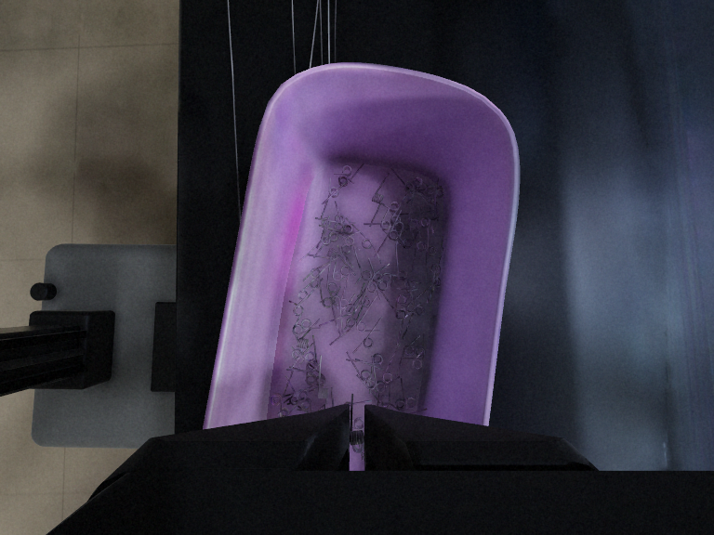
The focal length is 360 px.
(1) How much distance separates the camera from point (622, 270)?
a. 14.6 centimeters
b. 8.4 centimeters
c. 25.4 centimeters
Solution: a. 14.6 centimeters
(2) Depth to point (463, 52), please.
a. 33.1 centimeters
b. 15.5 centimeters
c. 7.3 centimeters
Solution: b. 15.5 centimeters
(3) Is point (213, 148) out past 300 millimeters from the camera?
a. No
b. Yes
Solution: a. No
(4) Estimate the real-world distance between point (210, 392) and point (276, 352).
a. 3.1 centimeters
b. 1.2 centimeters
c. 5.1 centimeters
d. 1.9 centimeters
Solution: c. 5.1 centimeters
